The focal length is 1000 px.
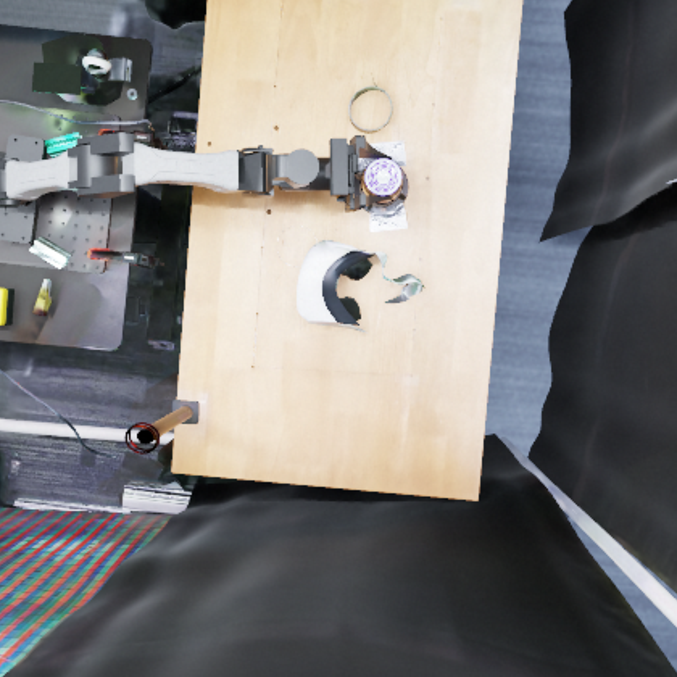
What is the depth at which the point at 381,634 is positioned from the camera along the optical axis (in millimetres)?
1345

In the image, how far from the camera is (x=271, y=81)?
6.256 ft

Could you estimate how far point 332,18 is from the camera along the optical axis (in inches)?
74.73

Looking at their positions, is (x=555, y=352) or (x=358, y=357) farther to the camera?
(x=555, y=352)

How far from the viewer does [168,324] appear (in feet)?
8.866

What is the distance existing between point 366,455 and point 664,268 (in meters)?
0.645

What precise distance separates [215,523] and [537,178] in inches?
50.98

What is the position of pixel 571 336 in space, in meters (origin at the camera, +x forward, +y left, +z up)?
(2.453, -0.568, 0.006)

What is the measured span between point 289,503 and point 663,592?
1.044m

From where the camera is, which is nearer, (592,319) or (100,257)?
(100,257)

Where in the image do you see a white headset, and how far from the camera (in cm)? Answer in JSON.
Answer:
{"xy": [316, 307], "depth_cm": 186.2}

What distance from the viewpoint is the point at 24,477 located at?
2829 mm

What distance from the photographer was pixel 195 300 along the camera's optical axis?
6.323 ft

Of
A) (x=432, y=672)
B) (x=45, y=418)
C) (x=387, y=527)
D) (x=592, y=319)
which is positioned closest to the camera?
(x=432, y=672)

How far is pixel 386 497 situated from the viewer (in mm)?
2159

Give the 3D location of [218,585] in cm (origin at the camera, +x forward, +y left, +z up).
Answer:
(165.2, 19.9, -41.1)

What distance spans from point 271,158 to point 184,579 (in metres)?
0.729

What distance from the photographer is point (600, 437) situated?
209.3 centimetres
